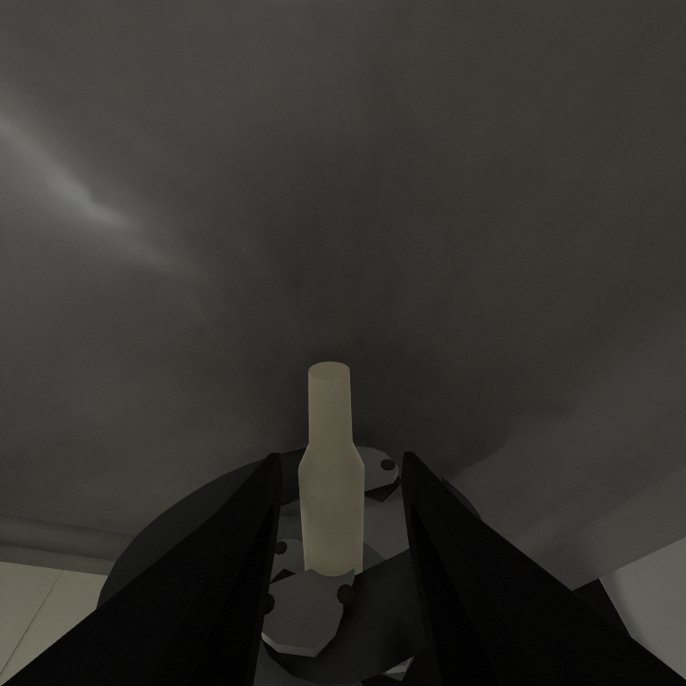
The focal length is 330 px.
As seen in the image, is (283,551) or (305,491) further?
(283,551)

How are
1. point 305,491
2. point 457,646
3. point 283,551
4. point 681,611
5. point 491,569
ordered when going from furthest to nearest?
1. point 681,611
2. point 283,551
3. point 305,491
4. point 457,646
5. point 491,569

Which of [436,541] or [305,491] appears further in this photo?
[305,491]

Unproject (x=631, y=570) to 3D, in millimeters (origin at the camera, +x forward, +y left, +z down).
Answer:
(212, -189, 148)

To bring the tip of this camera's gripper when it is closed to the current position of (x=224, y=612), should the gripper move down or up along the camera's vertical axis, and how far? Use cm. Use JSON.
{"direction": "down", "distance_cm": 2.5}

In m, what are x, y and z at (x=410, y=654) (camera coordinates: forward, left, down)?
(0.094, -0.020, 0.090)

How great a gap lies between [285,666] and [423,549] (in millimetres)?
52

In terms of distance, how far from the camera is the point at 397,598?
0.354 ft

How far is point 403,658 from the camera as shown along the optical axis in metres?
0.09

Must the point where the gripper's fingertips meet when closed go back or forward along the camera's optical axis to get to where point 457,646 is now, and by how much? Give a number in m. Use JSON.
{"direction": "back", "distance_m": 0.032}

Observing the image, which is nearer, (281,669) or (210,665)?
(210,665)

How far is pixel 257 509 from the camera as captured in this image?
0.256ft

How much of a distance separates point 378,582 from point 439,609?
3.9cm

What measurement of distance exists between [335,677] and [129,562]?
6.7 centimetres

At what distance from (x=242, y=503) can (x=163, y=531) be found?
0.05 meters

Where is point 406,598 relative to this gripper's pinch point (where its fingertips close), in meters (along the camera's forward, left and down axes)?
(0.001, -0.022, 0.044)

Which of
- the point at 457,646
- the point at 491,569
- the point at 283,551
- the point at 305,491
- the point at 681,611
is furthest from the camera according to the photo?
the point at 681,611

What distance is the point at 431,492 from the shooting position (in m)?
0.08

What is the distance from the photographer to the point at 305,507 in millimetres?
105

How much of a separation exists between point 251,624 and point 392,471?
0.07 metres

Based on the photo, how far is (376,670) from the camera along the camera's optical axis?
9.1 centimetres

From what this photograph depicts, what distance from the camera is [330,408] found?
0.301 ft

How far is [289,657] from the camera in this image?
0.307 feet

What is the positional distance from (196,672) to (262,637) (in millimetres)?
31

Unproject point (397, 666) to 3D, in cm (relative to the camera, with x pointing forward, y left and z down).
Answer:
(12.1, -2.0, 12.1)

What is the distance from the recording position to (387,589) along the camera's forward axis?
0.11 meters

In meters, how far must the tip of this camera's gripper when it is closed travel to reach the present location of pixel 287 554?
0.07
